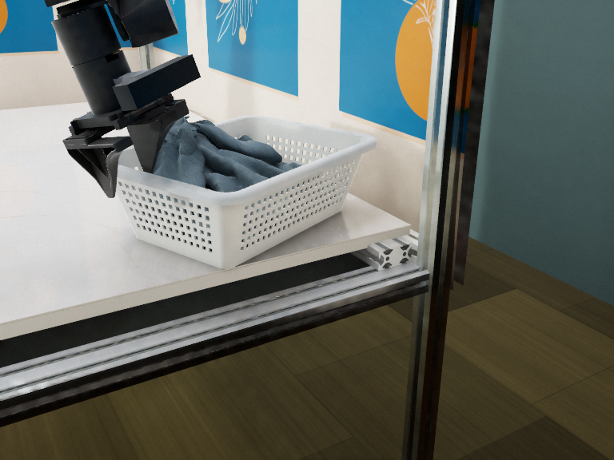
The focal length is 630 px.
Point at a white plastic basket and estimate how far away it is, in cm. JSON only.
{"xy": [222, 234], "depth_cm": 73.1}
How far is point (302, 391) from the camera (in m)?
1.80
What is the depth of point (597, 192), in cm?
224.0
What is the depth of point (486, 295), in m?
2.34
